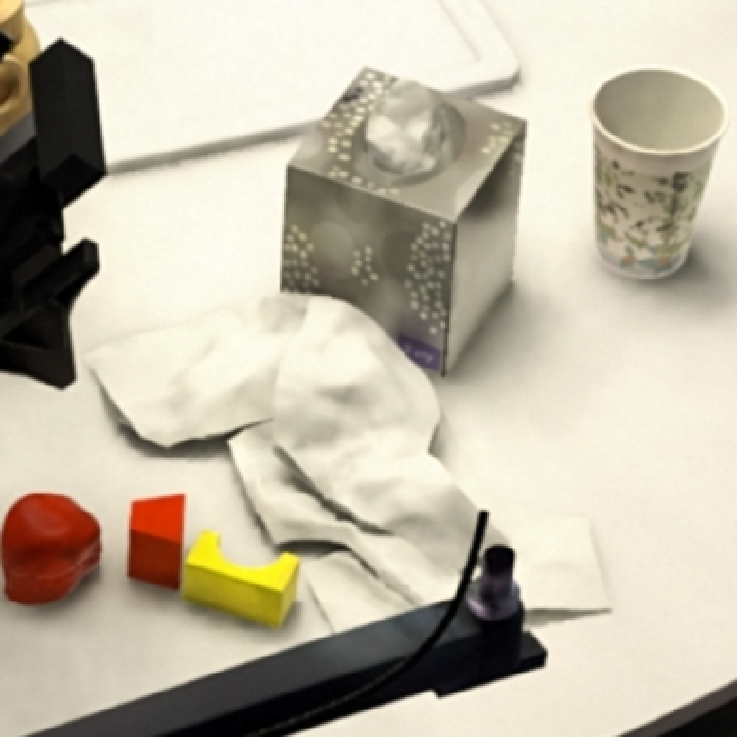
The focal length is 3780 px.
Check whether the distance from the camera to the yellow notched block @ (x=203, y=573) exceeds 4 m.
a. Yes
b. No
b. No
How far off is the tissue @ (x=404, y=114) from whoever took this picture?
a. 1.09 m
b. 2.29 m
c. 0.52 m
d. 4.84 m
b. 2.29 m
how far is it the tissue @ (x=404, y=114) to the yellow notched block @ (x=203, y=573)
a. 0.18 m
b. 0.32 m
b. 0.32 m
How far away does the point at (x=730, y=330) sit from the point where this was shot?
a. 2.39 m
b. 1.55 m
a. 2.39 m
